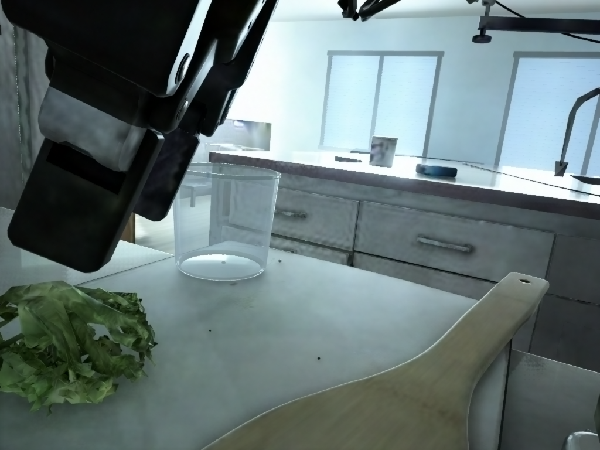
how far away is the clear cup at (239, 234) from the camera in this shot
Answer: approximately 24.9 cm
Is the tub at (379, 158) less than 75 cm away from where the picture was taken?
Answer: nope
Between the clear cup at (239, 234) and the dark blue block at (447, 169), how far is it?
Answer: approximately 122.6 cm
